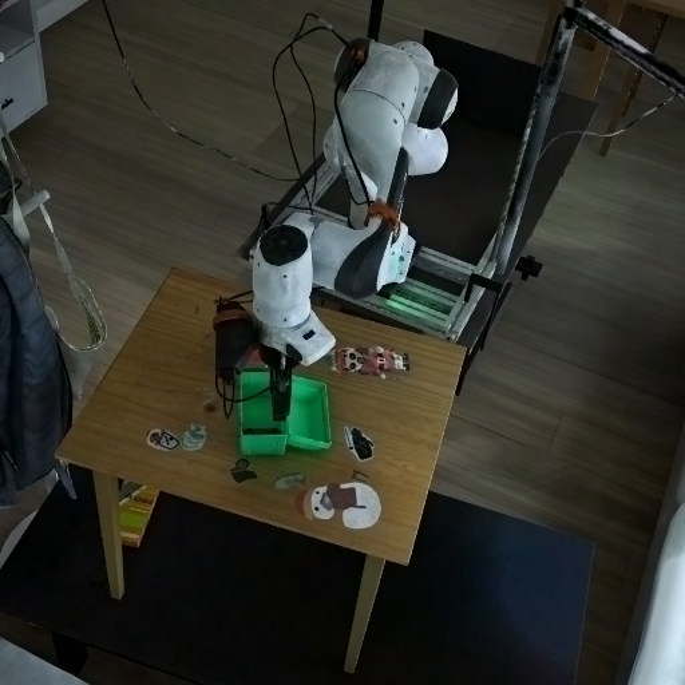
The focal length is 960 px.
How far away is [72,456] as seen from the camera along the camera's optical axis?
1.595m

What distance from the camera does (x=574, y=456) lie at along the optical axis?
291.7 cm

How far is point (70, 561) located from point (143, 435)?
1.840ft

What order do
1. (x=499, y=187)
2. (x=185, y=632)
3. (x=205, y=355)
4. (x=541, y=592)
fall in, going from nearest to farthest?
1. (x=205, y=355)
2. (x=185, y=632)
3. (x=541, y=592)
4. (x=499, y=187)

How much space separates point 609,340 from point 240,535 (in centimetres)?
168.2

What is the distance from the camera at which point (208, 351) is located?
179.1 centimetres

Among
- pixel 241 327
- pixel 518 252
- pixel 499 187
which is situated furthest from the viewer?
pixel 499 187

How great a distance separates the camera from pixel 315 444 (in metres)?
1.624

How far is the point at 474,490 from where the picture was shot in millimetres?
2788

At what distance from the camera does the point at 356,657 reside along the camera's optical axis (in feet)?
6.176

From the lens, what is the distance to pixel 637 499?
283.0 cm

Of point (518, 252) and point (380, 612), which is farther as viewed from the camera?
point (518, 252)

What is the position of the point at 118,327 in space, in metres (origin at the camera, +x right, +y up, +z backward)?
(-0.716, 0.049, -3.083)

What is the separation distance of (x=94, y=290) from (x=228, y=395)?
1.609 m

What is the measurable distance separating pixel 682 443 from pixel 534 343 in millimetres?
618

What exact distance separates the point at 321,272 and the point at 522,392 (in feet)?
5.841

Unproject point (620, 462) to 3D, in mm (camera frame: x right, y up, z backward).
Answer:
(841, -363, -2922)

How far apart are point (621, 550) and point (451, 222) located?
104.7cm

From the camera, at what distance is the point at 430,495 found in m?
2.260

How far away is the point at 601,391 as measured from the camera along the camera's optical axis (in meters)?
3.121

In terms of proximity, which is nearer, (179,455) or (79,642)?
(179,455)

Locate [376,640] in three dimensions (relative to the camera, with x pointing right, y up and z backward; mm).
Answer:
(70, -615, -1994)

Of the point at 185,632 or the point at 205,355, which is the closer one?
the point at 205,355
